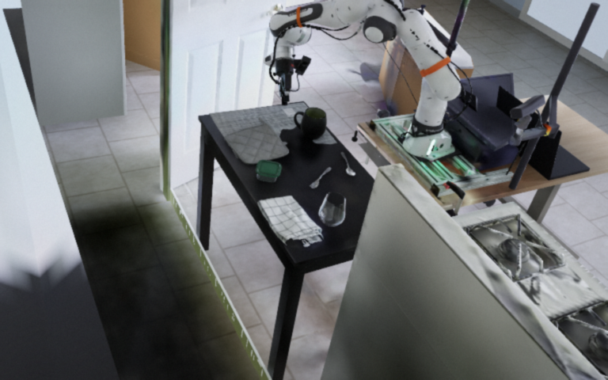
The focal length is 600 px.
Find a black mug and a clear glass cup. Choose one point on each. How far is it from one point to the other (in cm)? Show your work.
Black mug: at (315, 115), depth ≈ 250.8 cm
Clear glass cup: at (334, 203), depth ≈ 209.9 cm
Gap in the image plane ≈ 36.2 cm
Depth gap = 250.8 - 209.9 = 40.9 cm
Distance = √(gap in the image plane² + depth gap²) = √(36.2² + 40.9²) = 54.6 cm
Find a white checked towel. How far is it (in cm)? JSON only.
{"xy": [286, 214], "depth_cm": 207.0}
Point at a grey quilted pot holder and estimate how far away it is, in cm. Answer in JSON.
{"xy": [244, 142], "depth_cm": 237.5}
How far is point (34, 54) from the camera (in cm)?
326.0
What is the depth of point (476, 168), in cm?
247.5
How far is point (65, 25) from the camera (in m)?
3.244
